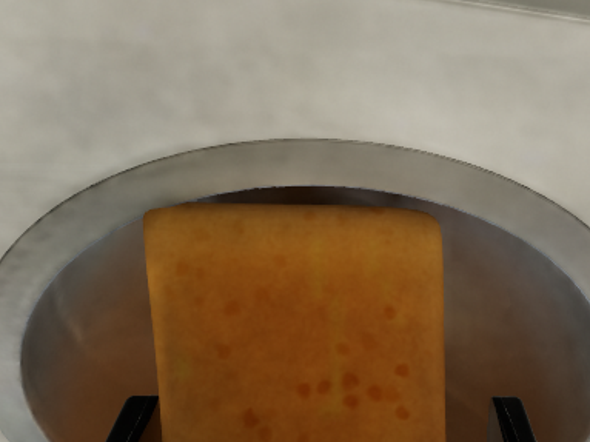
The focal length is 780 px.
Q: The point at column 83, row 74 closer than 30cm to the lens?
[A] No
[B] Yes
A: [B]
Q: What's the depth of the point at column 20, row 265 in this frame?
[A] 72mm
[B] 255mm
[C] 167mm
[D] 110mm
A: [C]
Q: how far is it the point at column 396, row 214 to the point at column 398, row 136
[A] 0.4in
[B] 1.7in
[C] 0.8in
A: [C]
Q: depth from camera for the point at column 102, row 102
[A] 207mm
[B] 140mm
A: [B]
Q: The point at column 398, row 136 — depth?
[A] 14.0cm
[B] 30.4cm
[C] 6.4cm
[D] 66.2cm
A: [A]
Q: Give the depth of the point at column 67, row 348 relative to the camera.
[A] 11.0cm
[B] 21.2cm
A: [B]
